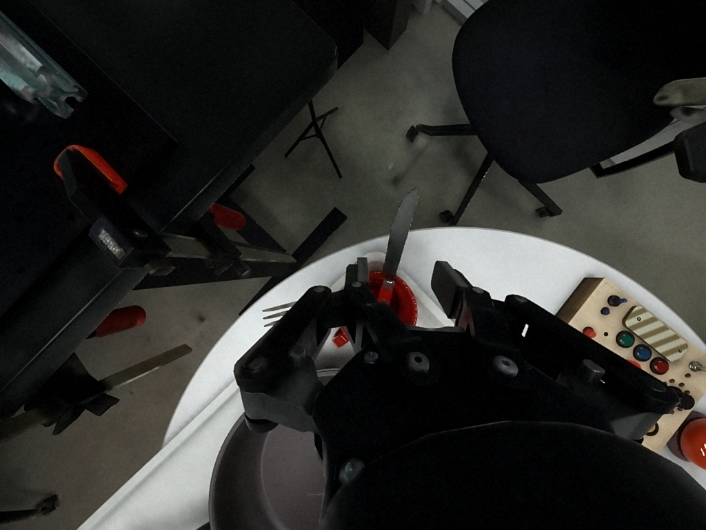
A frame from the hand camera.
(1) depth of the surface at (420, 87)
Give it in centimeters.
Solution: Roughly 109.9cm
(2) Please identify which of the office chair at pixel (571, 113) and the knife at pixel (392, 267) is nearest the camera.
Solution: The knife
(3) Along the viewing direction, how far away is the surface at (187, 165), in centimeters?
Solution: Roughly 18.2cm
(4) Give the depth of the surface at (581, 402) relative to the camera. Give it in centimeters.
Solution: Roughly 7.1cm
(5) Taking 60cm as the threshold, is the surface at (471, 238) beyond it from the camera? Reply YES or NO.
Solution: NO
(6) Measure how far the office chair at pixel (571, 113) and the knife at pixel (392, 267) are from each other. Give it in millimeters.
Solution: Roughly 717mm
